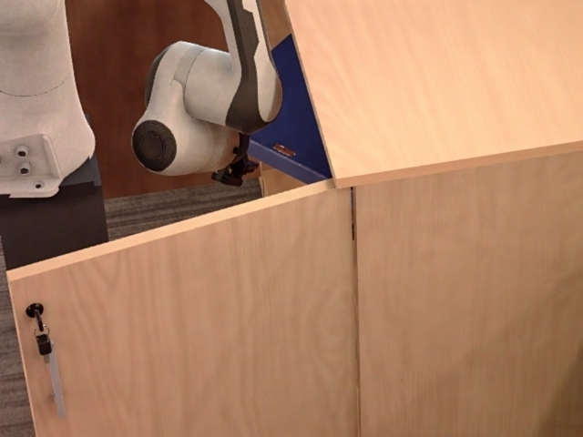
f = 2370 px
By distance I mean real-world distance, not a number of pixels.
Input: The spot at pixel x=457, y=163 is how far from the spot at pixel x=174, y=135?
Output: approx. 0.41m
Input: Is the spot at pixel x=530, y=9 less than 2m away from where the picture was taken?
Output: no
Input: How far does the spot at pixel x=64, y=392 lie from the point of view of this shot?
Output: approx. 3.05m
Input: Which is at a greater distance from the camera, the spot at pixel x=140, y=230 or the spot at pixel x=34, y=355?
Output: the spot at pixel x=140, y=230
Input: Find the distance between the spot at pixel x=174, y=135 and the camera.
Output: approx. 3.15m
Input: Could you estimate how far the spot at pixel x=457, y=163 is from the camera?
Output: approx. 2.97m
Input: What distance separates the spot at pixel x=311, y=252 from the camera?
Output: approx. 3.03m
